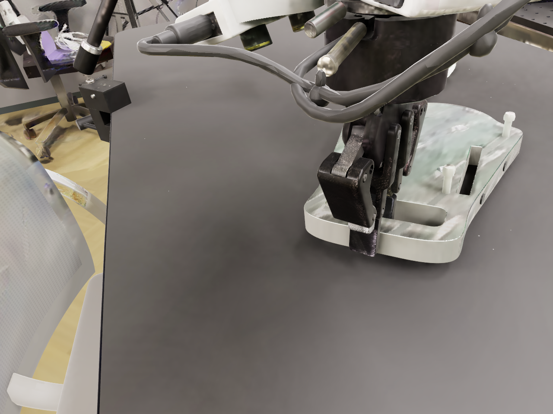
How long would a straight line from the surface at (104, 331) to the surface at (263, 390) be? I need it in meters.
Answer: 0.136 metres
Can you tell how far the surface at (292, 352) is from the camera? I need it in meters.
Answer: 0.294 metres
Is the surface at (295, 144) set back farther from the camera than the surface at (332, 391)? Write 1 for yes and 0 for no.
Answer: 1
Tell me the distance from the camera to the surface at (263, 390). I need it in meters.
Answer: 0.274 metres
What depth does the camera see the surface at (104, 331) at? I need it in meters.
Answer: 0.328 metres
Find the distance between the surface at (454, 120) and the camera. I need it in meters.
Answer: 0.483 metres
How far away does the surface at (288, 361) sit from the point where this was shot? I need it in meters.
Answer: 0.289 metres
